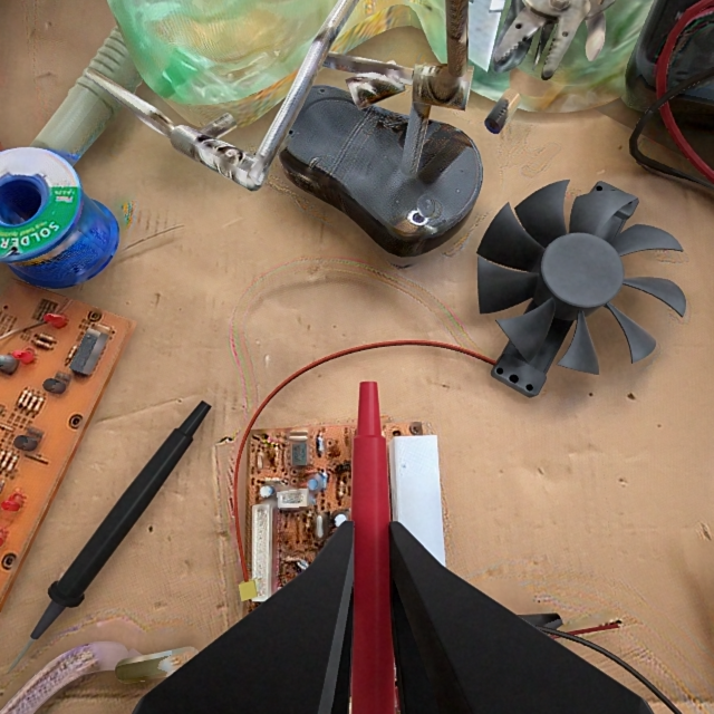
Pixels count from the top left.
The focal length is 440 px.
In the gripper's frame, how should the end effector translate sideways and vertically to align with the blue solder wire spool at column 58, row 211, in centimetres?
Left by 13.0 centimetres, up by 8.9 centimetres
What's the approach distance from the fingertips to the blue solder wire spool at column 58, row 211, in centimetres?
Approx. 9.6 centimetres
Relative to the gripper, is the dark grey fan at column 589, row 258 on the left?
No
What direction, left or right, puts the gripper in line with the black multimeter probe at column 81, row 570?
Left
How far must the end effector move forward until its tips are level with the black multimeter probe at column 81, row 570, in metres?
Approx. 0.045 metres
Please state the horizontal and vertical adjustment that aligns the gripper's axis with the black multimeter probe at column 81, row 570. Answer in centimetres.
Left by 11.2 centimetres, down by 4.8 centimetres
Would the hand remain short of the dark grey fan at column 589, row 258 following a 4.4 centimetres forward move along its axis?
Yes
